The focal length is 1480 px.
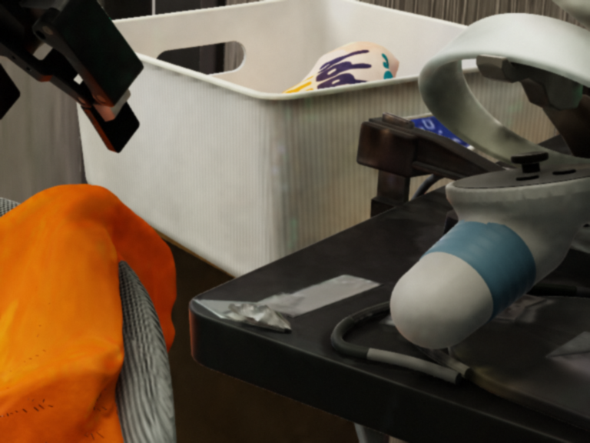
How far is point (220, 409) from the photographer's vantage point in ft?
4.899

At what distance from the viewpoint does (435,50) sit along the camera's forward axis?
134.1 centimetres

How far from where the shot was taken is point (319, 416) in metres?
1.571

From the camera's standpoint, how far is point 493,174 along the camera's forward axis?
0.609 meters

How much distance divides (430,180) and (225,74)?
66.5 cm

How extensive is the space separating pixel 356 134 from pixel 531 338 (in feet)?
1.641

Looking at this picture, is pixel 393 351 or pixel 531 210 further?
pixel 393 351

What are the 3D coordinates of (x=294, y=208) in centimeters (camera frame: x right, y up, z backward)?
(0.0, 0.9, -109.0)

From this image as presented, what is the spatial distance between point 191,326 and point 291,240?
0.452 m

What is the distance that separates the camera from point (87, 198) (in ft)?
2.641

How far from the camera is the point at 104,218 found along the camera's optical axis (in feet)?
2.644

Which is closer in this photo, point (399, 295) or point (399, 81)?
point (399, 295)

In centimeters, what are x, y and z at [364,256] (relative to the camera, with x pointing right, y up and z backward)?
(3.4, -1.7, -71.9)

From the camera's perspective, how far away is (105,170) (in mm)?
1330

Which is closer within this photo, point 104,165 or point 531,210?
point 531,210

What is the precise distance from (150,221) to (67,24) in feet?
1.908

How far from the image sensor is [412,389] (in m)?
0.579

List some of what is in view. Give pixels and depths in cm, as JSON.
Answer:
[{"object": "clamp", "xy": [419, 148], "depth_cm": 78.5}, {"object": "hand controller", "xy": [459, 270], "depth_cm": 54.3}]
